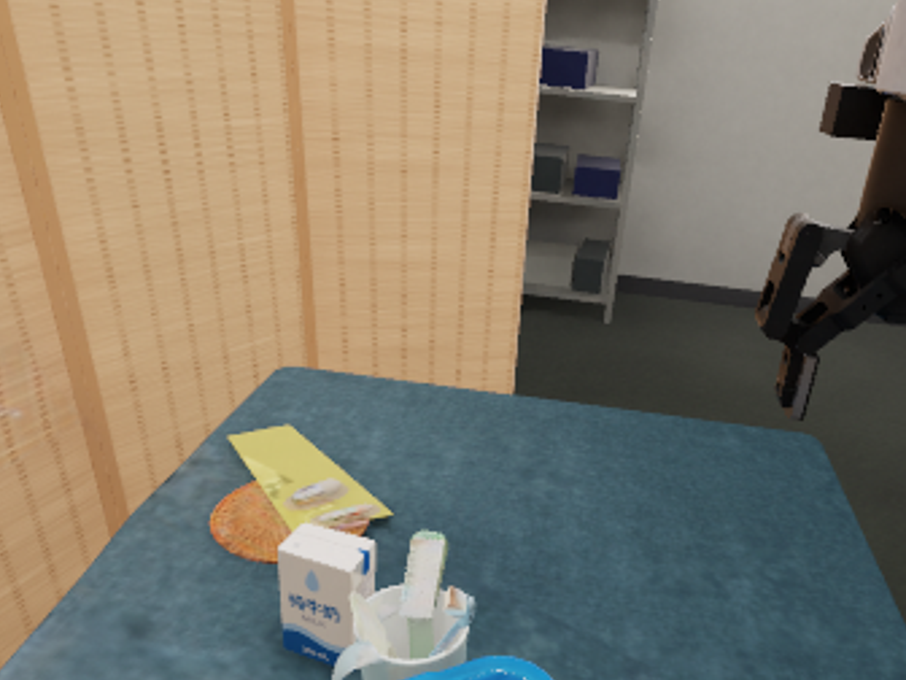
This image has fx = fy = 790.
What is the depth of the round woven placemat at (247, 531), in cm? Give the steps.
Physical size ≈ 6.5 cm
Edge pixels: (224, 547), (277, 512)
Apparent size = √((277 − 224)² + (547 − 512)²) = 64 px
Depth = focal length × physical size / apparent size = 790 × 6.5 / 64 = 80.2 cm
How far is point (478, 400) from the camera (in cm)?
110.6
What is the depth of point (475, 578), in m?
0.761
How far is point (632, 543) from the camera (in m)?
0.835
